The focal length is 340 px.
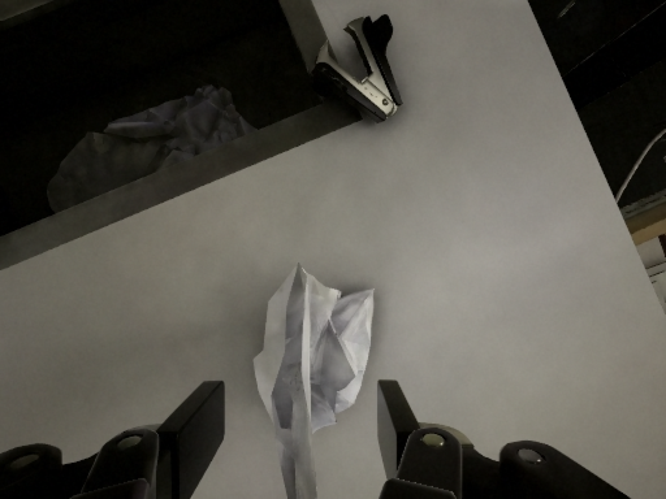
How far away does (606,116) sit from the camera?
1.112m

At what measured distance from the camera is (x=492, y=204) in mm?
221

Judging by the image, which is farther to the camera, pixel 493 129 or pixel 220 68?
pixel 220 68

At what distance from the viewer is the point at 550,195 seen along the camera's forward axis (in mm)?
222

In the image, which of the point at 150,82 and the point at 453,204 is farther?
the point at 150,82

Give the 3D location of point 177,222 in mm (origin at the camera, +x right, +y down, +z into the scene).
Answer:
(-99, -17, 215)

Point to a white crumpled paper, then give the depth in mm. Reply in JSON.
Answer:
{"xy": [302, 396], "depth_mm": 162}

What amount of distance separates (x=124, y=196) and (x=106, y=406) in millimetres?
133

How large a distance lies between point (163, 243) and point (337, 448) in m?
0.173

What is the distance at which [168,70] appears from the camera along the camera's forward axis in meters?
0.462

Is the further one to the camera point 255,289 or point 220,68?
point 220,68

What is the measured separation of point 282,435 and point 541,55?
279mm

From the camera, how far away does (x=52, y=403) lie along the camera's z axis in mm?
212

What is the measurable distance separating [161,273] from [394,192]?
15.8 centimetres

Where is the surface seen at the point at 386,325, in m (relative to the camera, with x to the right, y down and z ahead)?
(0.035, 0.049, 0.218)

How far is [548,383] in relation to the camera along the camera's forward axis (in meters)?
0.221

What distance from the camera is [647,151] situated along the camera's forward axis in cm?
110.3

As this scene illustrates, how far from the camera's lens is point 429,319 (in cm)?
21.9

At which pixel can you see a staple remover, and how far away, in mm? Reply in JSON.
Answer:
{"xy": [384, 89], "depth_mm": 206}
